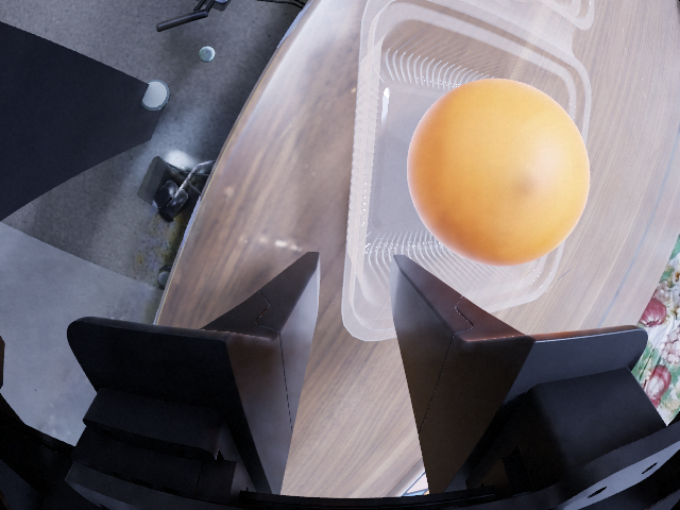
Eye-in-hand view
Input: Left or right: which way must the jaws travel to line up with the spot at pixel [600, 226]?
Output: right
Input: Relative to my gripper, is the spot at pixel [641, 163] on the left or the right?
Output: right
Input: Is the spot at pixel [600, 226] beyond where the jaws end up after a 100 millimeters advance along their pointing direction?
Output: yep
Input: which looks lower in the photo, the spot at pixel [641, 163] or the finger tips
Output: the finger tips
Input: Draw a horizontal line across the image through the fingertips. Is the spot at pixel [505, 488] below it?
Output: yep
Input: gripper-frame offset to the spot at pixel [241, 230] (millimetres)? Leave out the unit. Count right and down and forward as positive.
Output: (-47, -1, 28)
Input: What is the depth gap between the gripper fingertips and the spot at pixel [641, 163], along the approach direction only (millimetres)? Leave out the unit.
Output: 174
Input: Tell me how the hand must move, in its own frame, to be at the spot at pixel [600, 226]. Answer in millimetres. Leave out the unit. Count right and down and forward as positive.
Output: (242, 40, 139)
